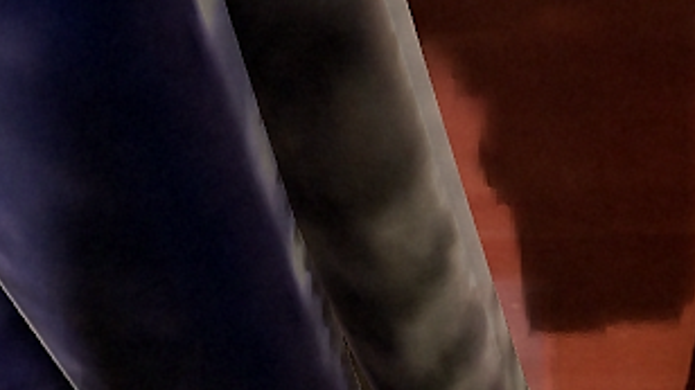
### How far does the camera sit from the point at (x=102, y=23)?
4.8 cm

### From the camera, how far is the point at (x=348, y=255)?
6.7 cm

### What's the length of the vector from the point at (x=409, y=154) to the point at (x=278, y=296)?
1.1 cm

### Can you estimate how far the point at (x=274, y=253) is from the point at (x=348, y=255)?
0.5 cm

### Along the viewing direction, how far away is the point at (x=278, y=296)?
6.6 cm

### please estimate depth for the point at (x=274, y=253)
6.4 cm

